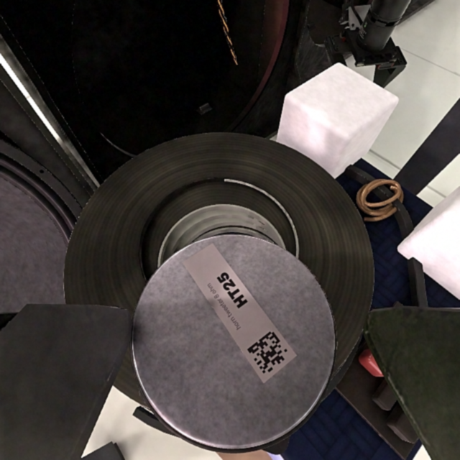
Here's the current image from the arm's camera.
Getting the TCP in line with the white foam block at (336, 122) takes 79 mm to the right and 44 mm up.
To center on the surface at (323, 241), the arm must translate right.
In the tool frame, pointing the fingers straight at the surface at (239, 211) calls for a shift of 3 mm to the right and 26 mm down.
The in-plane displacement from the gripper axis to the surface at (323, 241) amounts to 66 mm to the right and 36 mm down.
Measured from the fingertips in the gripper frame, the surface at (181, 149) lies 50 mm to the left, 18 mm up and 187 mm forward.
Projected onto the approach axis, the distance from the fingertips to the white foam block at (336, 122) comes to 161 mm.
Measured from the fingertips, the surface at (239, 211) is 148 mm away.
